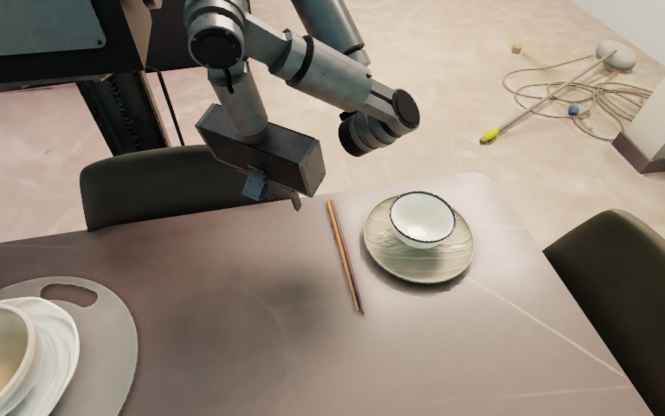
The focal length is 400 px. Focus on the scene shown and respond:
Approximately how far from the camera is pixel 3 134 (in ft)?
6.730

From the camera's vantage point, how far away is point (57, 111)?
7.183 ft

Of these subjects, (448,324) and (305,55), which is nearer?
(305,55)

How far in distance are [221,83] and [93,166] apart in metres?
0.424

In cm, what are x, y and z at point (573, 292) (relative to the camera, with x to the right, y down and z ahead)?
(44.6, 15.6, 73.7)

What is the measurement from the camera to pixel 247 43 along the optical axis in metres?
0.416

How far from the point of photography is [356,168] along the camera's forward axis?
195.3cm

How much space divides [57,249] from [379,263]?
22.41 inches

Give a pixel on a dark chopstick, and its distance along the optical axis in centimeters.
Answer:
(338,224), 74.8 centimeters

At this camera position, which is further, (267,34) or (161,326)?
(161,326)

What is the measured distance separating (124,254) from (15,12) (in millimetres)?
386

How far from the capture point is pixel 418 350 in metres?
0.604

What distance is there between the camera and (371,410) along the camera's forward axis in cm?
54.8

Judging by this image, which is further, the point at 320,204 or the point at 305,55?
the point at 320,204

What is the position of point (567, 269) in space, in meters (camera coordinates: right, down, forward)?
(0.435, 0.113, 0.736)

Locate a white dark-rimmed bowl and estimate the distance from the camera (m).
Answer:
[410,210], 0.745 m

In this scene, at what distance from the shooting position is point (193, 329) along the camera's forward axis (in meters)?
0.616

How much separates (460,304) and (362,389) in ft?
0.704

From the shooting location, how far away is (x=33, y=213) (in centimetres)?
172.0
